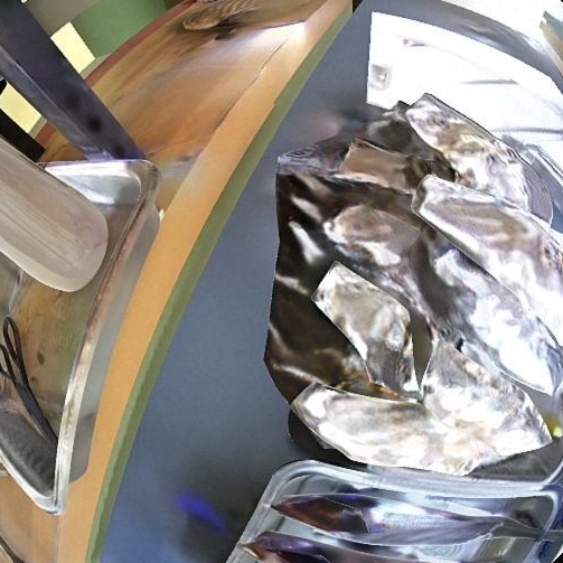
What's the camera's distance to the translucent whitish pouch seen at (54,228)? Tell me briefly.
168 mm from the camera.
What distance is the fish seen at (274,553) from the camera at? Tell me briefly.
Depth: 175 mm.
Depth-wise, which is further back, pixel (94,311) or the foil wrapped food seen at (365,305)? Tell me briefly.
I think the foil wrapped food seen at (365,305).
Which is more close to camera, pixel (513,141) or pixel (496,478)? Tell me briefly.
pixel (496,478)
